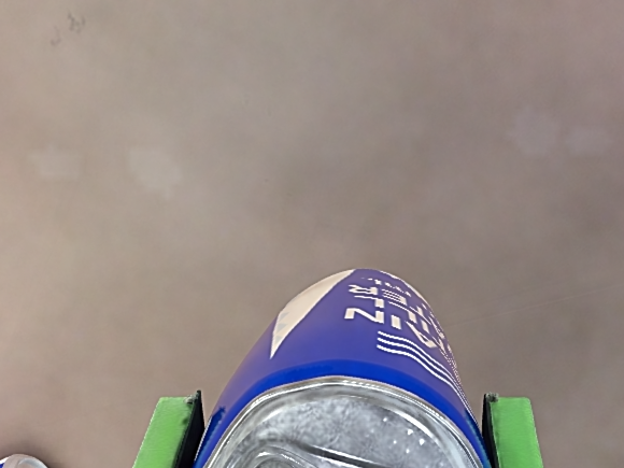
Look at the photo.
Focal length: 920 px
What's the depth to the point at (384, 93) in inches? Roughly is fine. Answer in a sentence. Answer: I'd estimate 17 inches.
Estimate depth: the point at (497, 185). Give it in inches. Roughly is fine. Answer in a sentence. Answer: It's about 17 inches away.
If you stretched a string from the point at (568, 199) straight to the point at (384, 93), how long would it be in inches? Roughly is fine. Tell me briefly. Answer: Best guess: 4 inches.
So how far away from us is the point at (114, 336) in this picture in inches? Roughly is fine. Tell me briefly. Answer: Looks like 18 inches.
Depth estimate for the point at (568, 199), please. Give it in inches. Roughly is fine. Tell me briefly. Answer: Estimated at 17 inches.
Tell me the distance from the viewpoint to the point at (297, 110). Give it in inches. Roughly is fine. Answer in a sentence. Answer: It's roughly 17 inches from the lens.
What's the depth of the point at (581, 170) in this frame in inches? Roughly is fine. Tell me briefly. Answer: Roughly 17 inches from the viewpoint.
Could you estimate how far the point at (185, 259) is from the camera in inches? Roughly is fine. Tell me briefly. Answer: Depth: 18 inches.
